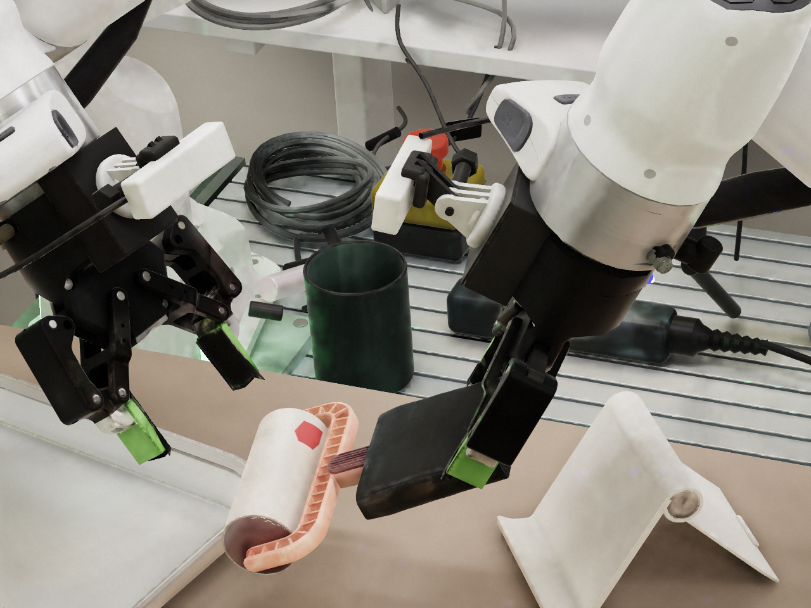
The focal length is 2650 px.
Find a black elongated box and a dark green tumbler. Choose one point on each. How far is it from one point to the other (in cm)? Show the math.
Black elongated box: pixel (656, 327), depth ≈ 204.3 cm
Dark green tumbler: pixel (353, 342), depth ≈ 201.5 cm
Gap in the image plane ≈ 23.4 cm
Depth gap = 204.3 − 201.5 = 2.8 cm
Straight-line distance = √(gap in the image plane² + depth gap²) = √(23.4² + 2.8²) = 23.6 cm
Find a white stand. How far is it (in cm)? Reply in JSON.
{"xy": [612, 458], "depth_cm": 159.4}
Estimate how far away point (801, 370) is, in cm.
204.8
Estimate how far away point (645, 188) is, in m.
1.348
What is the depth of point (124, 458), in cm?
172.8
